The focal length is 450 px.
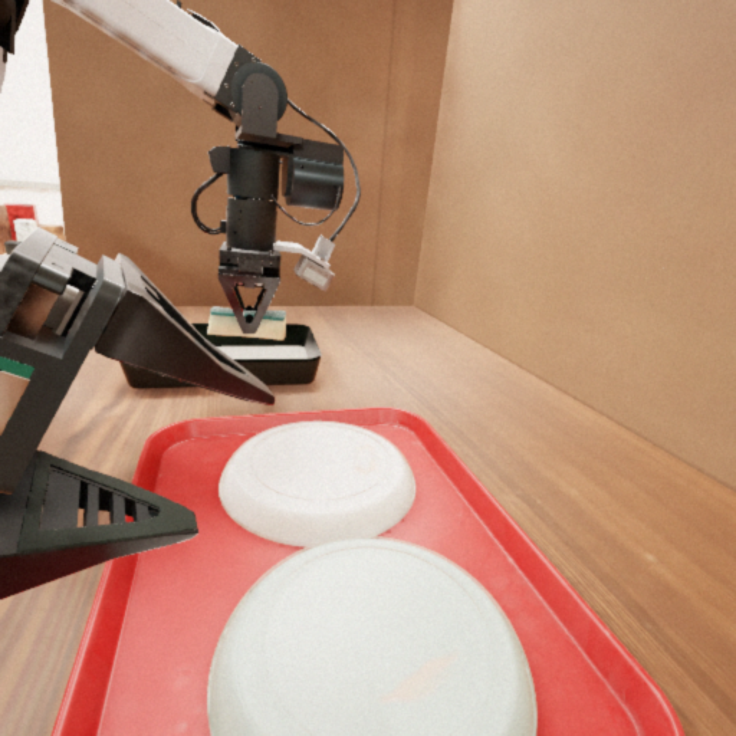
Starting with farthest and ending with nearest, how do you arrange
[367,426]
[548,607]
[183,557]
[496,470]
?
[367,426], [496,470], [183,557], [548,607]

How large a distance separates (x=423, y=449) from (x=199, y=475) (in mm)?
233

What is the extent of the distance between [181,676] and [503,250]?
783 mm

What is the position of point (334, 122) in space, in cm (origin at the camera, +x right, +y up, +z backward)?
(-7.4, 54.0, -100.1)

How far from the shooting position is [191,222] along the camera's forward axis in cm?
98.1

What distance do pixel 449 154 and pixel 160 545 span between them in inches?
40.82

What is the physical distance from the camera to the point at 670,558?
1.212 ft

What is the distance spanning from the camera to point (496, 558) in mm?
352

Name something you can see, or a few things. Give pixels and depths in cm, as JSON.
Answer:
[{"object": "white plate", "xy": [360, 486], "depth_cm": 39.2}]

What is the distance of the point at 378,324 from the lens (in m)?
1.010

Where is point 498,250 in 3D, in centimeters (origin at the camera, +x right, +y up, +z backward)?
(24.4, 22.0, -85.1)

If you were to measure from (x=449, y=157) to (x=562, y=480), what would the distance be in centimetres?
80.9

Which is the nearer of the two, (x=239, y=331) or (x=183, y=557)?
(x=183, y=557)

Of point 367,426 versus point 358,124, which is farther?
point 358,124

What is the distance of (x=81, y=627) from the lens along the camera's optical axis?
277mm

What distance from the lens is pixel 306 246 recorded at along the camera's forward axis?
1.076 meters

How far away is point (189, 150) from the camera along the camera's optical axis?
934 mm

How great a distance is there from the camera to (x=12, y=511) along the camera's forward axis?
0.508 ft
